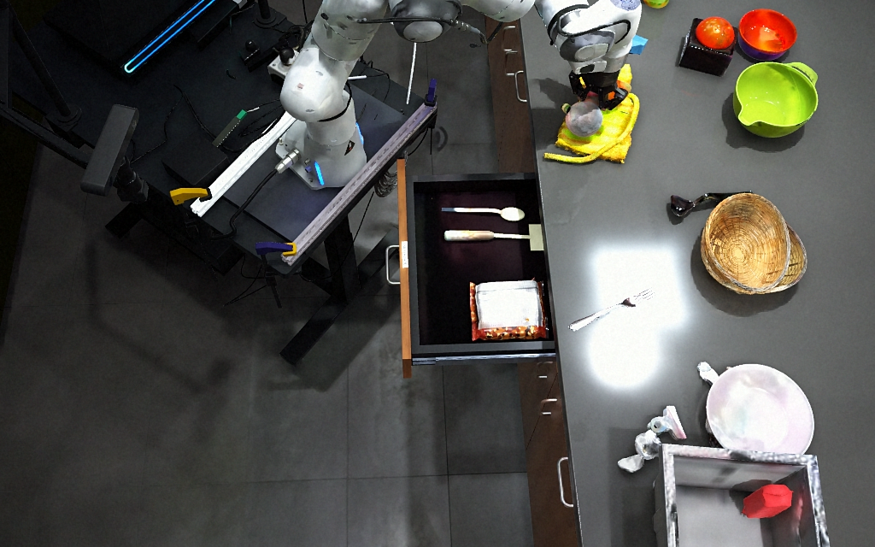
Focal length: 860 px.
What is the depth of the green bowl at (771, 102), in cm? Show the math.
Actual span ~ 19.2 cm
Edge pixels: (733, 99), (817, 99)
Span in the image = 817 - 733 = 84 px
Depth = focal length * actual span / span in the image = 860 * 19.2 / 84 = 196.6 cm
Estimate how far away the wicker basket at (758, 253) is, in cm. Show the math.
Actual span ~ 18.9 cm
Edge pixels: (704, 243), (790, 243)
Span in the image = 790 - 704 = 86 px
Depth = focal length * actual span / span in the image = 860 * 18.9 / 86 = 189.0 cm
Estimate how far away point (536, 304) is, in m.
1.897
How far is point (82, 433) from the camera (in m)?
2.603
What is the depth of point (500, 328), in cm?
188.2
